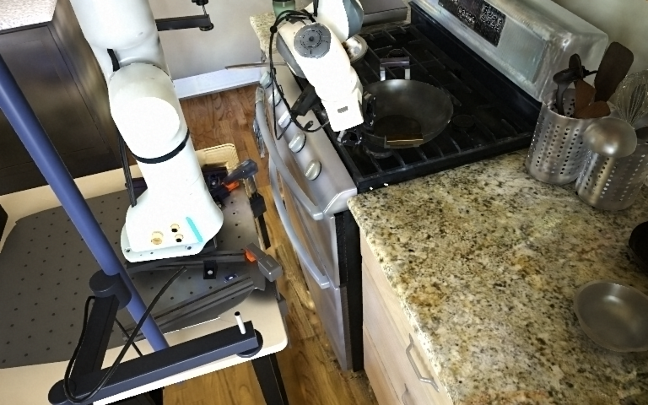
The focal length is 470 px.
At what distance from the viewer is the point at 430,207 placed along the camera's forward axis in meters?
1.06

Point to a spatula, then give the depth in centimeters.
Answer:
(616, 55), 91.7 centimeters

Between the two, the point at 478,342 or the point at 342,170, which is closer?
the point at 478,342

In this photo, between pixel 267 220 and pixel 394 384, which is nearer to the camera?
pixel 394 384

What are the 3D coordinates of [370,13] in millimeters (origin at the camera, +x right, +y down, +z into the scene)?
(170, -686, 1711)

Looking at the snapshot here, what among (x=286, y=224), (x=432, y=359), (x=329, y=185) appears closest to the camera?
(x=432, y=359)

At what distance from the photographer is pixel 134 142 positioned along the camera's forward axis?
2.484ft

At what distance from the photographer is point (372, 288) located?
116.6cm

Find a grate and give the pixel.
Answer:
(385, 178)

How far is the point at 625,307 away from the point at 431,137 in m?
0.52

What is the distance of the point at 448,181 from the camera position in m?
1.11

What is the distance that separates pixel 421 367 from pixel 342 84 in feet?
1.89

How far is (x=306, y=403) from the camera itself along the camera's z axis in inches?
66.31

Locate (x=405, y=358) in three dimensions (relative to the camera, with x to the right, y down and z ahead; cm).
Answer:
(18.0, 34.3, 103.7)

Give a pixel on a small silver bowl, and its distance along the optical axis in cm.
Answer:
[616,320], 82.4 cm

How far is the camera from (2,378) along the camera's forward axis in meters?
0.86

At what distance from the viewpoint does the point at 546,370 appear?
2.523 feet

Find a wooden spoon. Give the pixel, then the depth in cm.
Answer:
(591,111), 92.3 cm

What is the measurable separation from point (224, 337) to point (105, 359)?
0.45 meters

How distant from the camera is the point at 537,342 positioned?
31.70 inches

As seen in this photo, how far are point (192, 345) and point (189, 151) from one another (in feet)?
1.48
